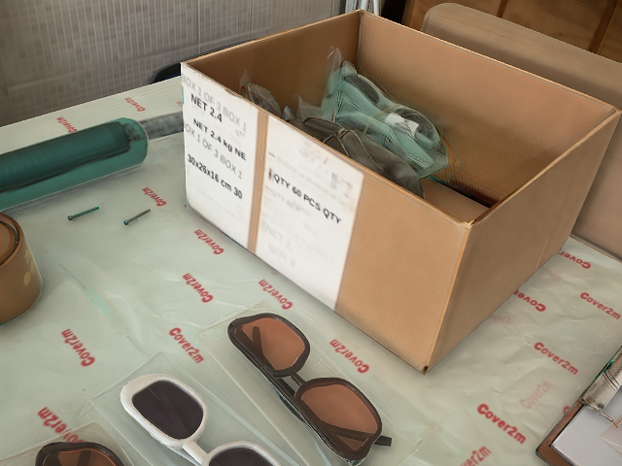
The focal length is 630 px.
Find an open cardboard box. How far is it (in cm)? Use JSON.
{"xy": [485, 221], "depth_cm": 42.0}
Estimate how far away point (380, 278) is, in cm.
48.5
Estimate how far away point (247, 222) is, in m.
0.584
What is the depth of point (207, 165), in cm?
59.1
